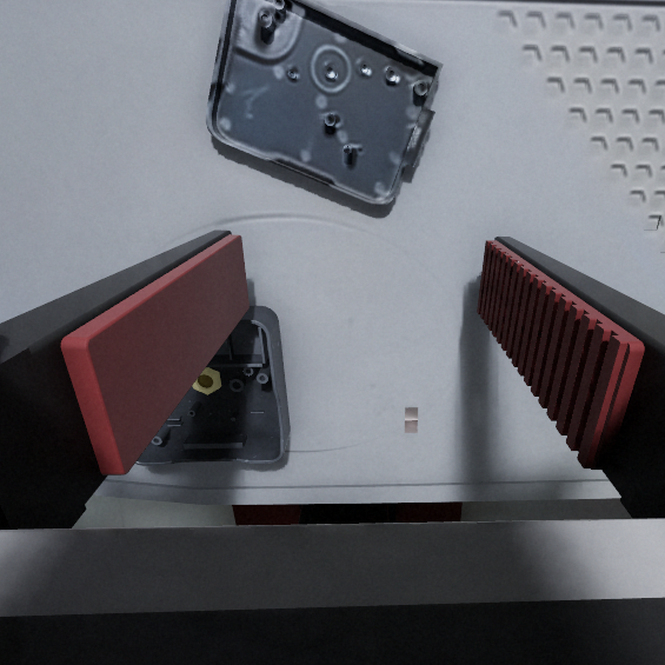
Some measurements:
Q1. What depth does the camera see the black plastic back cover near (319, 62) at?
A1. 11.6 cm

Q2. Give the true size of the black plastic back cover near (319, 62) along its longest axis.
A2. 6.0 cm

